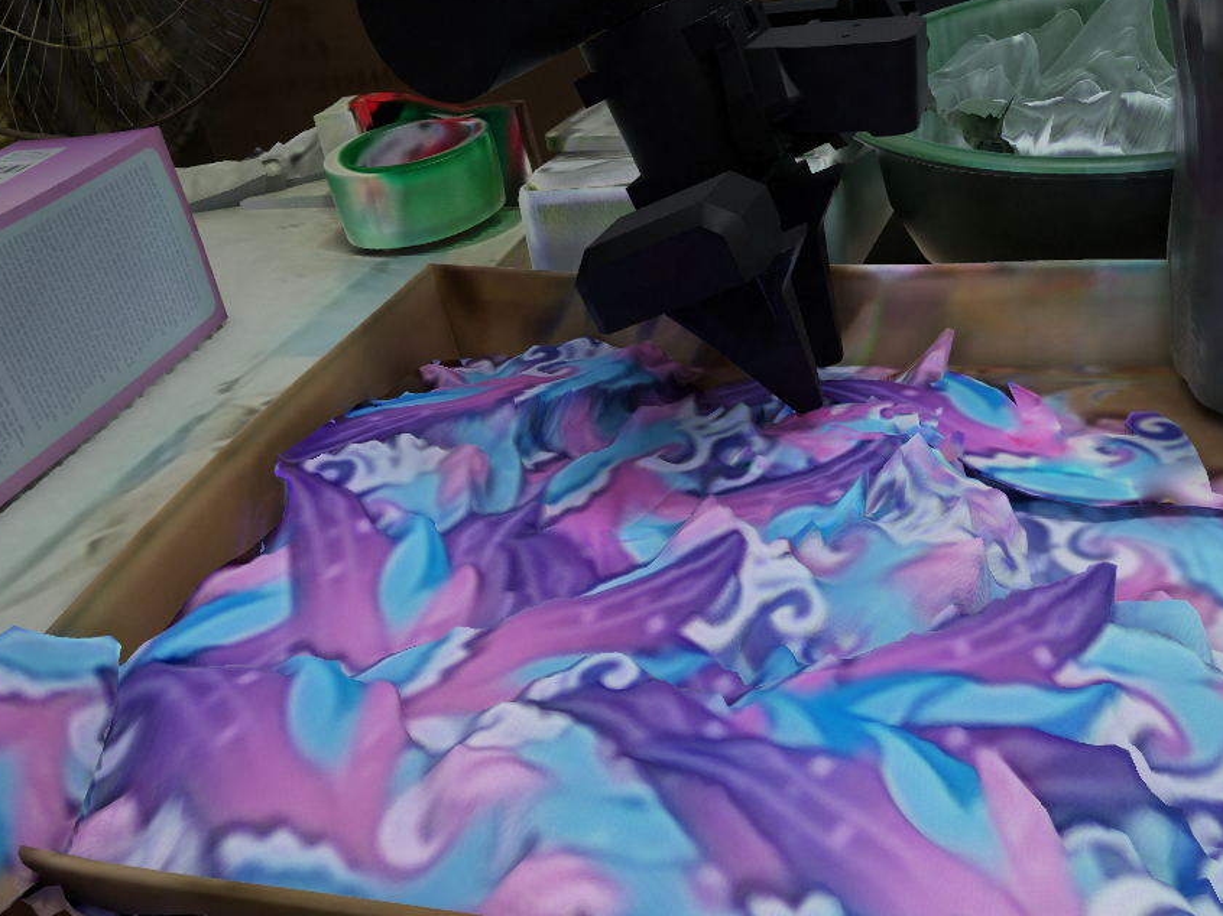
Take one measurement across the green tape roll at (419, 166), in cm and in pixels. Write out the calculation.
Actual span: about 13.6 cm
Edges: (326, 181), (536, 143)
Span in the image = sqrt((536 - 326)^2 + (181 - 143)^2) = 213 px
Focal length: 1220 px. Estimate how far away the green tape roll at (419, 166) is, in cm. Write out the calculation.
Depth = focal length * actual span / span in the image = 1220 * 13.6 / 213 = 77.9 cm
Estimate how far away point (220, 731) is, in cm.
33.2
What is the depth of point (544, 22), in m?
0.360
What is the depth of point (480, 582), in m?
0.399
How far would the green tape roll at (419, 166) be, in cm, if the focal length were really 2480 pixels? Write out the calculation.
Depth = focal length * actual span / span in the image = 2480 * 13.6 / 213 = 158.3 cm
